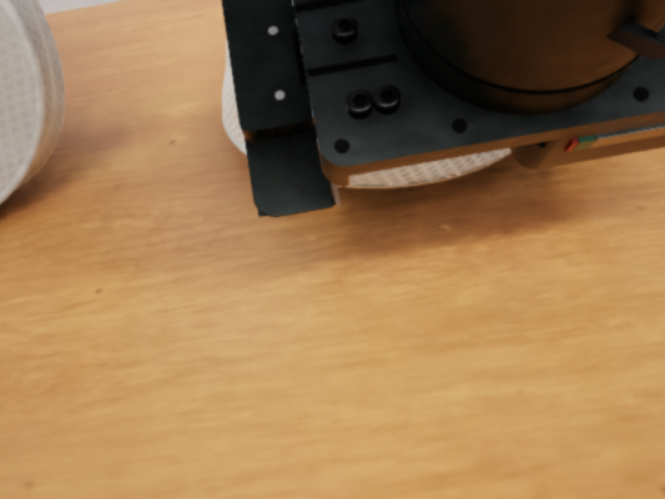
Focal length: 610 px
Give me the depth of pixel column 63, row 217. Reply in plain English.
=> It's 27.3 cm away.
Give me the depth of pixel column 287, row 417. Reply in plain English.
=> It's 17.9 cm away.
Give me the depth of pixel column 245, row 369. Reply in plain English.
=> It's 19.4 cm away.
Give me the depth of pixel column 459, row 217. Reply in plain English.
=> It's 23.5 cm away.
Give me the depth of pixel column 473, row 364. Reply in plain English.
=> It's 18.4 cm away.
